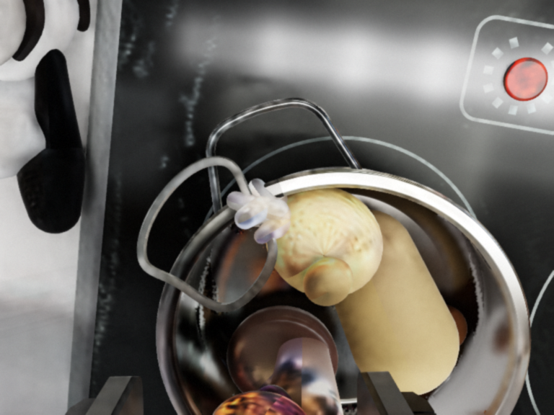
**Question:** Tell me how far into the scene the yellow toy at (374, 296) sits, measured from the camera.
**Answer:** The depth is 0.169m.

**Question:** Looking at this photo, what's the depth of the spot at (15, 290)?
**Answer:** About 0.212m from the camera.

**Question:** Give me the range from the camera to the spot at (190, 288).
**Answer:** 0.155m.

